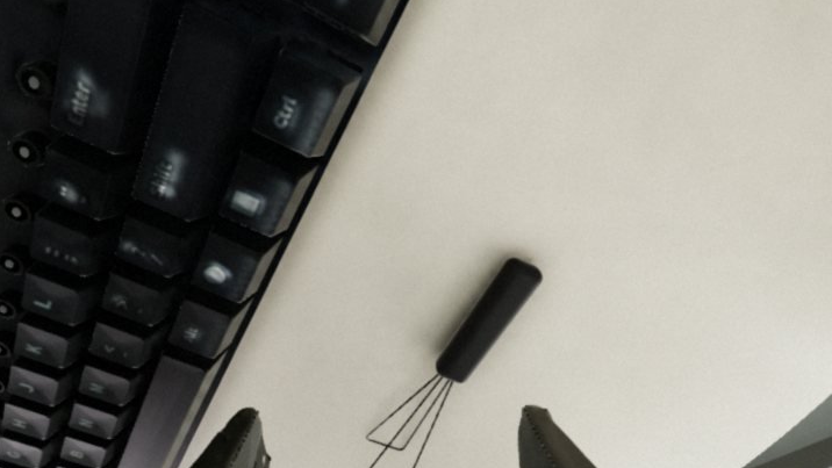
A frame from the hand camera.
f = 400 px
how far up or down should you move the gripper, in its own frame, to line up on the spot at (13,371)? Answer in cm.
The gripper should go 1.4 cm down.
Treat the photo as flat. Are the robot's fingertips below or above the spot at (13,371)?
The robot's fingertips appear below the spot at (13,371) in the photo.
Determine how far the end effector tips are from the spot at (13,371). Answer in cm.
Roughly 11.8 cm.
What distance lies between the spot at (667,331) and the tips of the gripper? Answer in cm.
About 11.3 cm from the spot at (667,331).
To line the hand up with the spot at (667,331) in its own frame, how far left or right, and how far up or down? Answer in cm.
You'd move 10.0 cm right and 1.9 cm down.
